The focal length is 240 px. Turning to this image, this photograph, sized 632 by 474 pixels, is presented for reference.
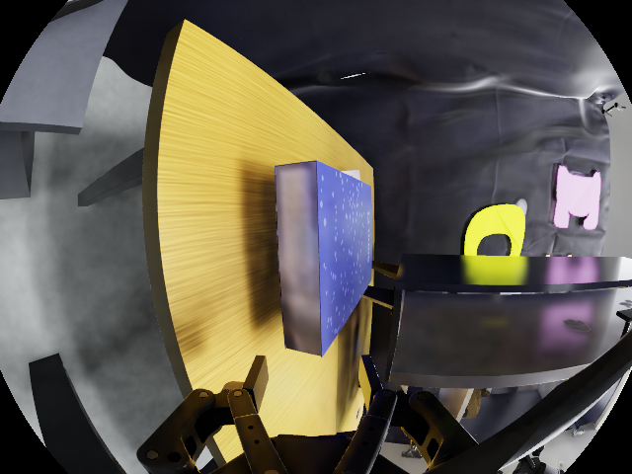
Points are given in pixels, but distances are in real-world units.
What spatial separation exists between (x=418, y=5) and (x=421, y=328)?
73.3 cm

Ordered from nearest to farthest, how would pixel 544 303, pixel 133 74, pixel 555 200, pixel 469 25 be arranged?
pixel 544 303 < pixel 469 25 < pixel 133 74 < pixel 555 200

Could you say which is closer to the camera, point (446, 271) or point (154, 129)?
point (154, 129)

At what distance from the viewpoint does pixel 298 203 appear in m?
0.181

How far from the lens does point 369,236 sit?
0.378 meters

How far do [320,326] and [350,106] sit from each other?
0.913m

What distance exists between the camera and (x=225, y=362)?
17.8cm

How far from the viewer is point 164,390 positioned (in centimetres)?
72.8

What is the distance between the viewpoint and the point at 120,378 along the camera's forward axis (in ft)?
1.823

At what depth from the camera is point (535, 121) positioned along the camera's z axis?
0.564 metres

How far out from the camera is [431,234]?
3.022ft

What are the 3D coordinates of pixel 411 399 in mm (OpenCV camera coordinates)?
(49, 83, 94)

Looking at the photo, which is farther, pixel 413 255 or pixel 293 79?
pixel 293 79

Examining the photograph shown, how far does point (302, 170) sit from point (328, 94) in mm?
895

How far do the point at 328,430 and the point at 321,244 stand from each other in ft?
1.844

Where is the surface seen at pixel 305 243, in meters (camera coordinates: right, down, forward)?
(-0.008, 0.005, 0.183)

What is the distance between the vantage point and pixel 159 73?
0.119 metres

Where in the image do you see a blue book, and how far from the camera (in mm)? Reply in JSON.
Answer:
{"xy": [324, 222], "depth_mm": 186}
